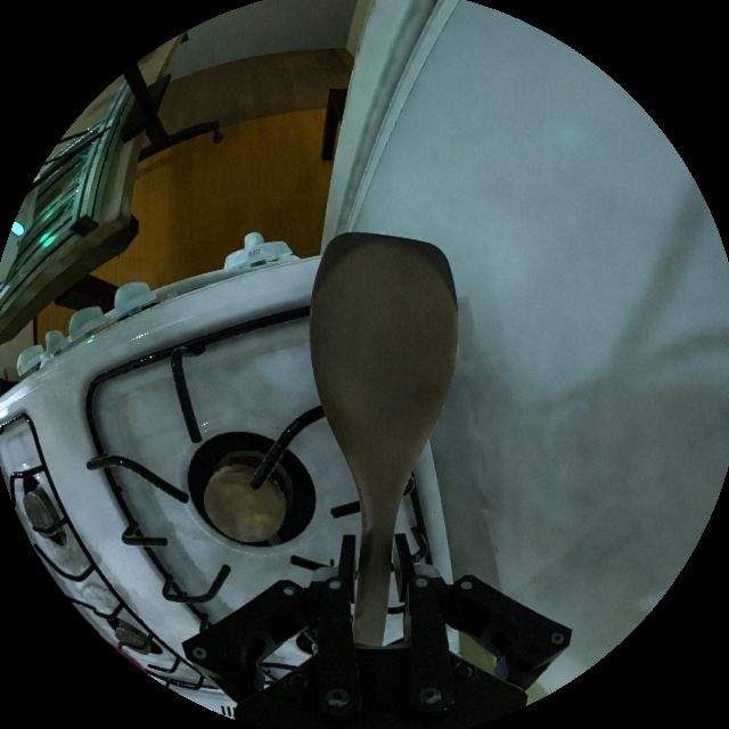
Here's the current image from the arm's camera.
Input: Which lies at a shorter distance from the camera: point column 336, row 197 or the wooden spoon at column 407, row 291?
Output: the wooden spoon at column 407, row 291
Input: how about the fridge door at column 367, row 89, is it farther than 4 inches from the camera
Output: yes
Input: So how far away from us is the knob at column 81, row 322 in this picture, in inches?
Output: about 5.6 inches
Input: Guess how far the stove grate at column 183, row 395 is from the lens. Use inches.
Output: about 4.3 inches
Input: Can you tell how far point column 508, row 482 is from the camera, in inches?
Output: about 6.4 inches
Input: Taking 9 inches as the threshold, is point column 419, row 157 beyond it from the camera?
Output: no
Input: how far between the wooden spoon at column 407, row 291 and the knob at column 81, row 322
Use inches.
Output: about 11.6 inches
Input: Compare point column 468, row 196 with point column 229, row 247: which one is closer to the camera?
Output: point column 468, row 196
